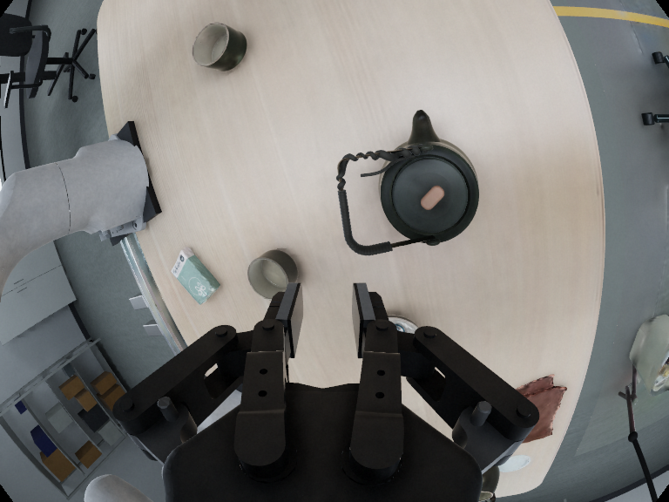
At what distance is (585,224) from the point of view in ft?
0.727

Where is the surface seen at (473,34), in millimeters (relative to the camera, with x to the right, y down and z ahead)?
(138, -216, 197)

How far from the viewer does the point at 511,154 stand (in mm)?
230

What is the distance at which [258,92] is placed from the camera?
28.4cm

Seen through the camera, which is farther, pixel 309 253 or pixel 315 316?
pixel 315 316

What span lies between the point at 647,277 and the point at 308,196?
4.915ft

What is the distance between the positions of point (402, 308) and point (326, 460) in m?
0.282

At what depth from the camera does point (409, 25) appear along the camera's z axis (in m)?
0.213

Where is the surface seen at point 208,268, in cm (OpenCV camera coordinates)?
(-19.2, 2.7, 39.9)

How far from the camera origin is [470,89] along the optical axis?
0.723ft

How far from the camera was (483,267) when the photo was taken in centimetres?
27.8

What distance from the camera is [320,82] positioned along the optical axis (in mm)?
262

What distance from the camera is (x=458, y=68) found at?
216 mm

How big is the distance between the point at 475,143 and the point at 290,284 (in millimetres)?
224

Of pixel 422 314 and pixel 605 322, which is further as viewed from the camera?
pixel 605 322

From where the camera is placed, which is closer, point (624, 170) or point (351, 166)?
point (351, 166)

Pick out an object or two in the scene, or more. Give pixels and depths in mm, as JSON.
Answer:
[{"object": "black teapot", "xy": [436, 185], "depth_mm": 203}, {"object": "dark grey-green cup", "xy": [268, 271], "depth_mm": 358}]

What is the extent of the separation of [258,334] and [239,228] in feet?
0.908
